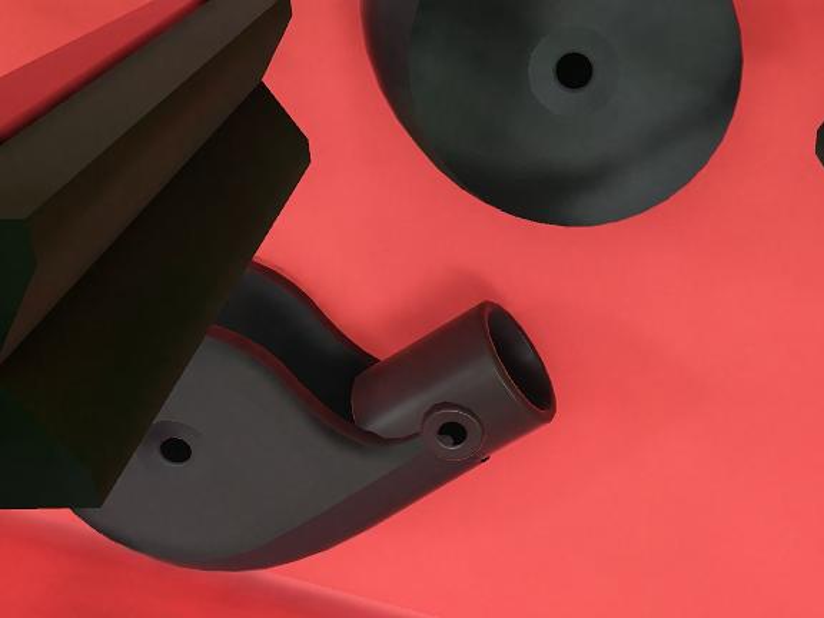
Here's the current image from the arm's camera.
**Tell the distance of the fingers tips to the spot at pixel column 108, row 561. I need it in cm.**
12 cm.

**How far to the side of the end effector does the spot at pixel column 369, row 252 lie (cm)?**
Left by 3 cm.

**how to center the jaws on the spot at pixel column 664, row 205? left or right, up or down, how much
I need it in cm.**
Right by 2 cm and down by 3 cm.

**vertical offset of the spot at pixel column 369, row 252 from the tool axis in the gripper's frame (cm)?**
Down by 4 cm.

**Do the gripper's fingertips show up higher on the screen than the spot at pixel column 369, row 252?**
Yes.

